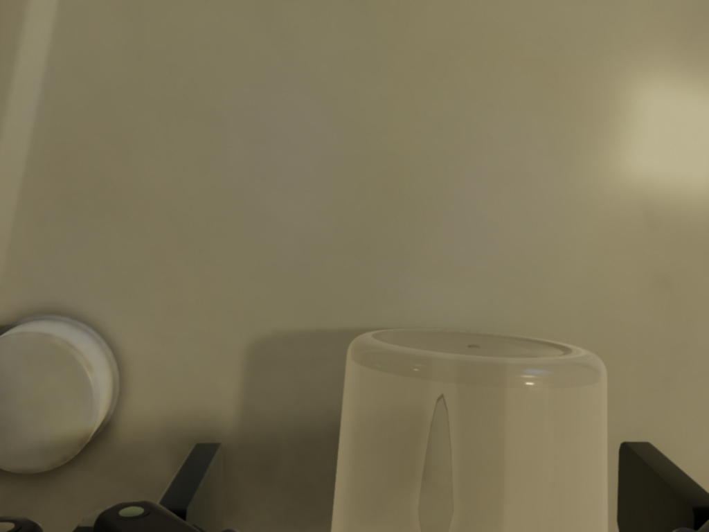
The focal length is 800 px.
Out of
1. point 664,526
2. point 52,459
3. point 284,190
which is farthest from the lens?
point 284,190

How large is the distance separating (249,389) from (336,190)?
59 millimetres

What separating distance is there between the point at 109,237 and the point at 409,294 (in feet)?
0.27

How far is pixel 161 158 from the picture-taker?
8.26 inches

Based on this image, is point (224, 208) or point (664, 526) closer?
point (664, 526)

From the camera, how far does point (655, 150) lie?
225 mm

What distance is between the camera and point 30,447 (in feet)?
0.63

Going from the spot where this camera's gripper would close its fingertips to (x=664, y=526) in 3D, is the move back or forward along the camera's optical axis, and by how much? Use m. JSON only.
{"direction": "back", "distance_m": 0.038}

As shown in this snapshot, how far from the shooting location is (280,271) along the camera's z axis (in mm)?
216

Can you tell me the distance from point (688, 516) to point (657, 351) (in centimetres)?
10.0

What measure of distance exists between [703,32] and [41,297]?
7.62 inches

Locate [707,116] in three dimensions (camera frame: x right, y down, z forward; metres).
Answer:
(0.099, -0.042, 0.226)

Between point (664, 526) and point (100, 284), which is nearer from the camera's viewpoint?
point (664, 526)

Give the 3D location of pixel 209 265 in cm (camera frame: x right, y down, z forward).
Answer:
(-3.9, 0.0, 21.4)

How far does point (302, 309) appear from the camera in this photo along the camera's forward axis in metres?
0.22

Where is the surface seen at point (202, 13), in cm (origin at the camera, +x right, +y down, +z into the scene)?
(-3.9, -6.5, 20.8)

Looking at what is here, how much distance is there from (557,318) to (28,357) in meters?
0.14

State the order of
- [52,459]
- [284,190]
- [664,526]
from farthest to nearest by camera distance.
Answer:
[284,190]
[52,459]
[664,526]

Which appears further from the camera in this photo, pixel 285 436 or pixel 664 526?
pixel 285 436

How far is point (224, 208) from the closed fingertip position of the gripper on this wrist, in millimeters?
83

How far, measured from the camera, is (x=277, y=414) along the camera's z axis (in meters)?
0.22

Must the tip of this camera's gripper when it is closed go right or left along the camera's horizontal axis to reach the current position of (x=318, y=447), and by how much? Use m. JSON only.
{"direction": "left", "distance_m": 0.024}

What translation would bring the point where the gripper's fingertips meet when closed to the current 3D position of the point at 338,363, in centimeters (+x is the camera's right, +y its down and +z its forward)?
(-1.9, -2.0, 3.5)

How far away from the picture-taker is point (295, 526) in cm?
22.4

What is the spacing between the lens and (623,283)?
22.8cm

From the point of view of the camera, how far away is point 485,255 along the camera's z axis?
8.75 inches

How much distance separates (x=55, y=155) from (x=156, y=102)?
2.9 centimetres
